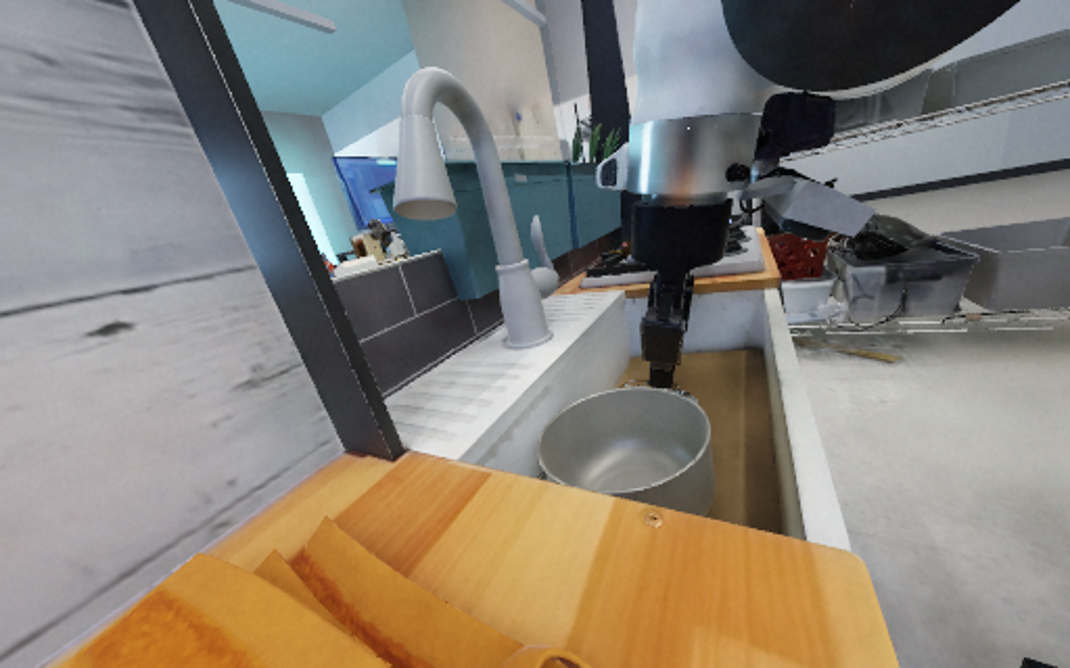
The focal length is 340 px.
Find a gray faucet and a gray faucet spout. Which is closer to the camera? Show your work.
Gray faucet: pixel (529, 330), depth ~ 31.4 cm
Gray faucet spout: pixel (421, 142), depth ~ 20.1 cm
Comparison: 20.1 < 31.4
Answer: gray faucet spout
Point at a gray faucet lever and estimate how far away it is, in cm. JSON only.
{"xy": [546, 291], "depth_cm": 33.7}
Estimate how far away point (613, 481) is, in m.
0.278
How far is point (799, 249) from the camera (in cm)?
123.4
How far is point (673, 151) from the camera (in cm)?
22.9
